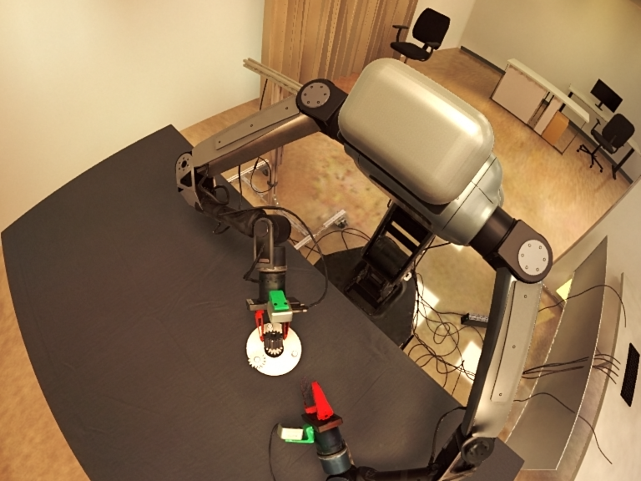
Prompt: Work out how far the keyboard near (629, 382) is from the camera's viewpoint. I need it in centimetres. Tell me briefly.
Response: About 87.8 centimeters.

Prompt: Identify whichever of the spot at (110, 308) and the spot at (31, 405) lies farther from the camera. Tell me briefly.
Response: I think the spot at (31, 405).

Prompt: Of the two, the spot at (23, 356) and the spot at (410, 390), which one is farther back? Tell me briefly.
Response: Probably the spot at (23, 356).

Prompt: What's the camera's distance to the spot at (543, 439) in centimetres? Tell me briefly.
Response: 83.2 centimeters from the camera.

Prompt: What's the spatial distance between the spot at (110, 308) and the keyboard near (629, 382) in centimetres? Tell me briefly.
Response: The distance is about 227.8 centimeters.

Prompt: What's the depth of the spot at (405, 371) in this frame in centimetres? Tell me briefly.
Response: Maybe 75.1 centimeters.

